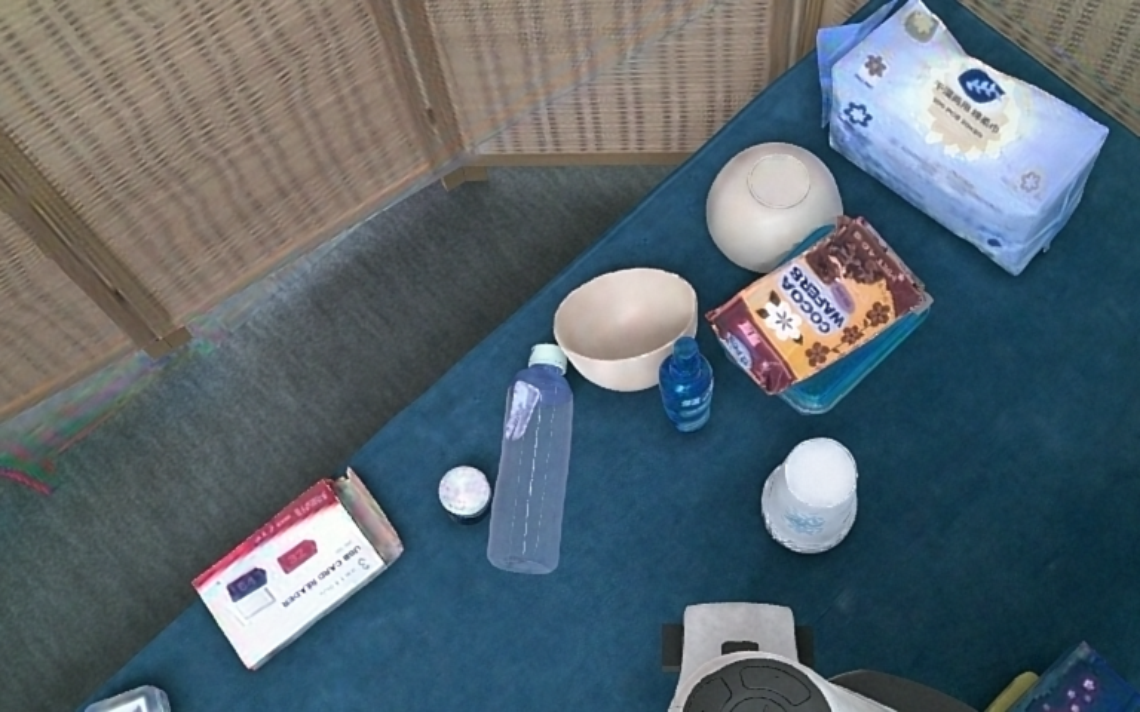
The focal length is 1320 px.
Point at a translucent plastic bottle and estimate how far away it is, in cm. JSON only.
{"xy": [545, 465], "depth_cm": 102.6}
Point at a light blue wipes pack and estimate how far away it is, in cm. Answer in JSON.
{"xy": [961, 135], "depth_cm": 106.4}
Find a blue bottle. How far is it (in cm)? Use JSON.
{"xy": [680, 410], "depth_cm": 102.4}
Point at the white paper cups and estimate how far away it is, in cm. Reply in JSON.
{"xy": [823, 494], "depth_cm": 95.8}
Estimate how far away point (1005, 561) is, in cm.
102.9
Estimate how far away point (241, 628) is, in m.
1.03
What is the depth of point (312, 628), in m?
1.05
